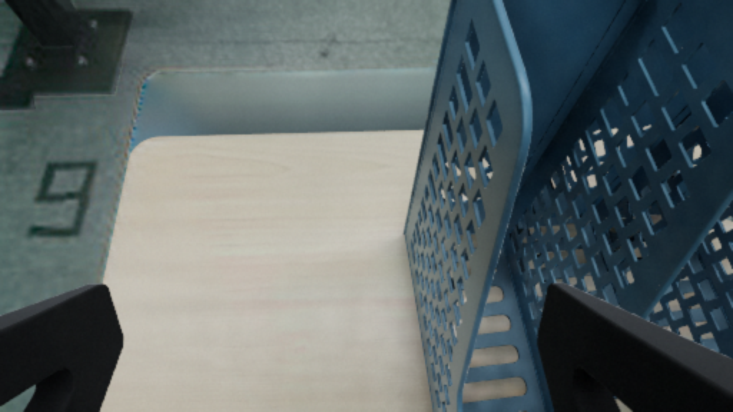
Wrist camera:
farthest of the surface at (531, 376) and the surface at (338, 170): the surface at (338, 170)
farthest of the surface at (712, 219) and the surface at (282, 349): the surface at (282, 349)
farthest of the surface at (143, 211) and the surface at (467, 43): the surface at (143, 211)
